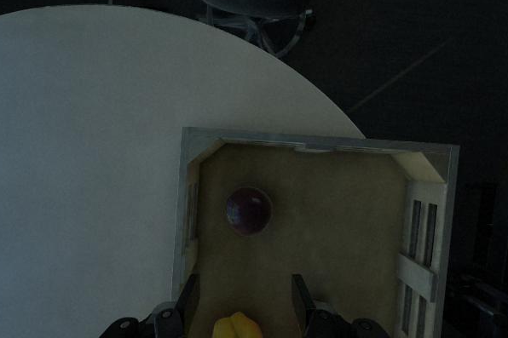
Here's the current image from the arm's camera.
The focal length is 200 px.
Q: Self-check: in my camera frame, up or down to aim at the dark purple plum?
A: up
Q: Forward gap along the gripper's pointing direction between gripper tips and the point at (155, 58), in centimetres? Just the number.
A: 11.6
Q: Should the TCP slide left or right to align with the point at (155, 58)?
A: left
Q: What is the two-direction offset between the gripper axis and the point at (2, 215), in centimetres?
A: 32.3 left, then 1.6 up
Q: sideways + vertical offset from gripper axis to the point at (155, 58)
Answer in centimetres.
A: 11.6 left, then 21.9 up
